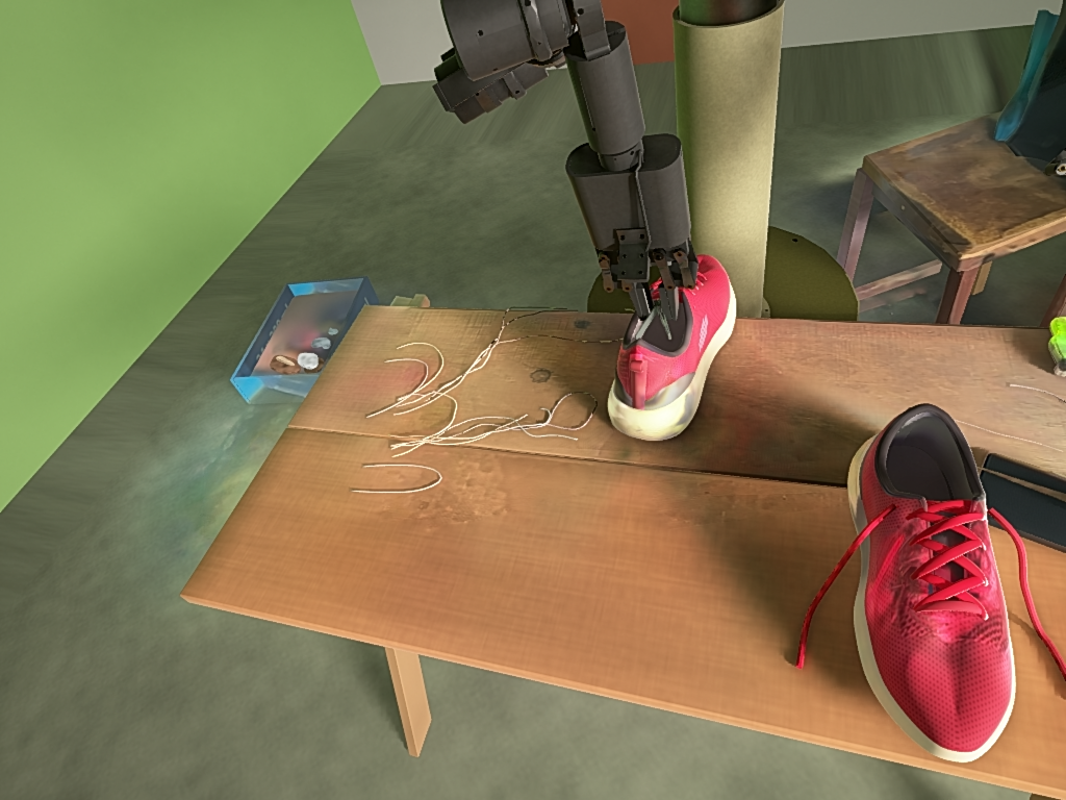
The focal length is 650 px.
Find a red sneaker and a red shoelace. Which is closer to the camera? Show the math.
Red sneaker: at (962, 694), depth ≈ 47.0 cm
Red shoelace: at (1034, 621), depth ≈ 53.0 cm
Comparison: 47.0 < 53.0
Closer to the camera: red sneaker
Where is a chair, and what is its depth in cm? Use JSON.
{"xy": [963, 198], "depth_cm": 121.8}
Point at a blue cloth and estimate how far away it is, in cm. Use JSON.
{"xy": [1038, 48], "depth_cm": 128.8}
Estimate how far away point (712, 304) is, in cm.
77.2
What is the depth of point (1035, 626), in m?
0.531
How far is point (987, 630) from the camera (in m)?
0.479
